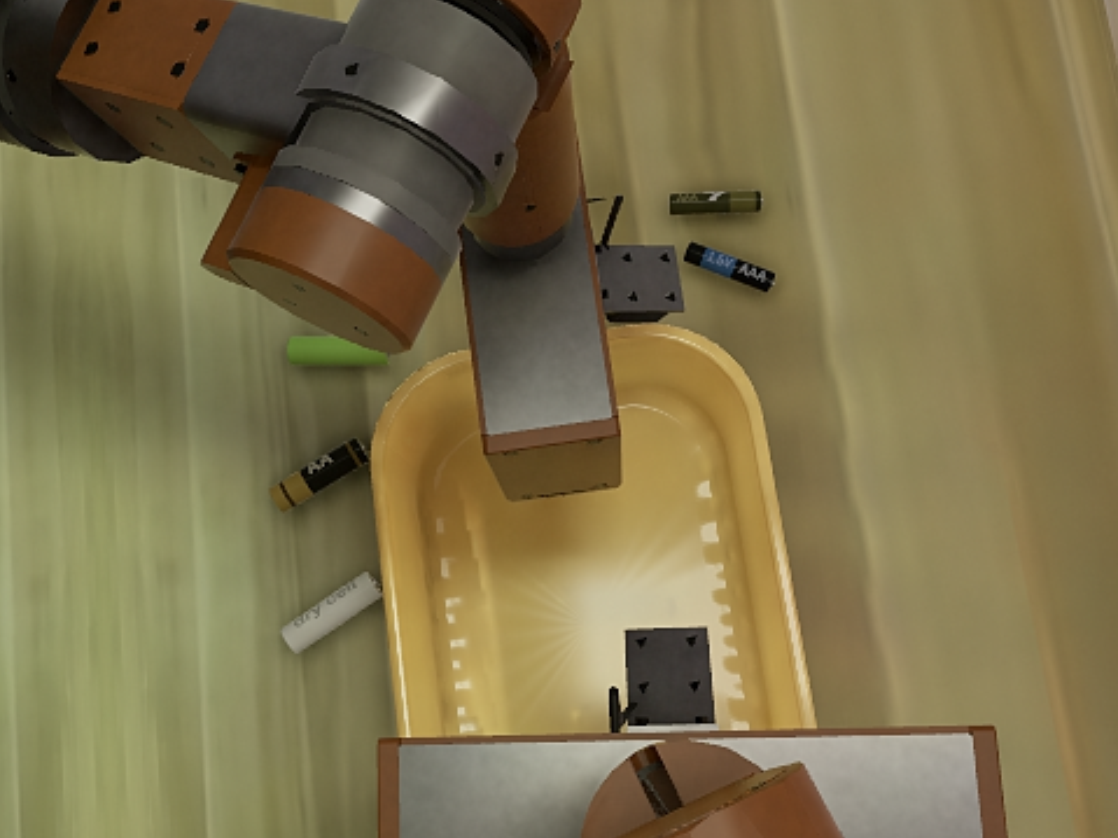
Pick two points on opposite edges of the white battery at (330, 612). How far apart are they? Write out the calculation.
Actual size ≈ 5.1 cm
Edge pixels: (287, 642), (377, 581)
Apparent size = √((377 - 287)² + (642 - 581)²) = 109 px
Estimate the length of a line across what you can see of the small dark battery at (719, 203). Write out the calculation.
Actual size ≈ 4.4 cm
Edge pixels: (669, 203), (762, 203)
Apparent size = 762 - 669 = 93 px
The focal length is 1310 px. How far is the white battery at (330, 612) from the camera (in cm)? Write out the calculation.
Distance = focal length × actual size / apparent size = 1310 × 5.1 / 109 = 61.3 cm
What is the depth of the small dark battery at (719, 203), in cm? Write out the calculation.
Distance = focal length × actual size / apparent size = 1310 × 4.4 / 93 = 62.0 cm
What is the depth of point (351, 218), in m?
0.271
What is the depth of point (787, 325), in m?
0.627
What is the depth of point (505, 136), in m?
0.284
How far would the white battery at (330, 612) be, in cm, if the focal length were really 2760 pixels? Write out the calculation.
Distance = focal length × actual size / apparent size = 2760 × 5.1 / 109 = 129.1 cm
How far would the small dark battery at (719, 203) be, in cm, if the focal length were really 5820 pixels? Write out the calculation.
Distance = focal length × actual size / apparent size = 5820 × 4.4 / 93 = 275.4 cm
